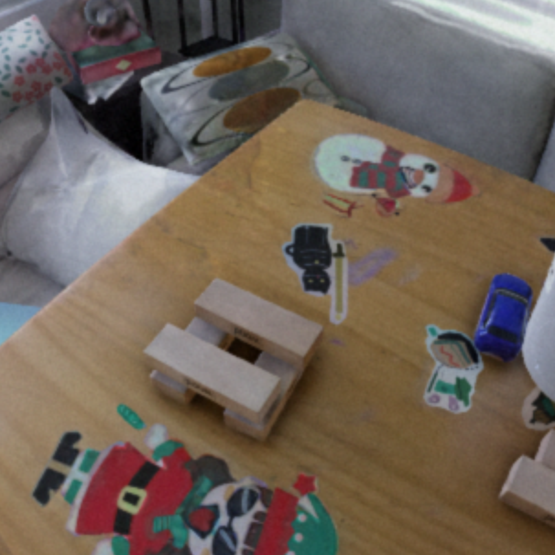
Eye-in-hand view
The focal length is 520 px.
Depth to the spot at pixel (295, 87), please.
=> Approx. 134.4 centimeters
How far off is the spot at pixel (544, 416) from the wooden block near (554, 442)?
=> Approx. 2.9 centimeters
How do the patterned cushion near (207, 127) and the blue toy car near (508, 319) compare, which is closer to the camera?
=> The blue toy car
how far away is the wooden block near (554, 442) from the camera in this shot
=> Approx. 26.2 centimeters
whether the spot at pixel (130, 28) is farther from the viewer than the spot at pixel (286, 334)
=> Yes
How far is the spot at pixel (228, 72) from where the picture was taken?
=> Approx. 128.0 centimeters
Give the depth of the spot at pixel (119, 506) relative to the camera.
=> Approx. 25.3 centimeters
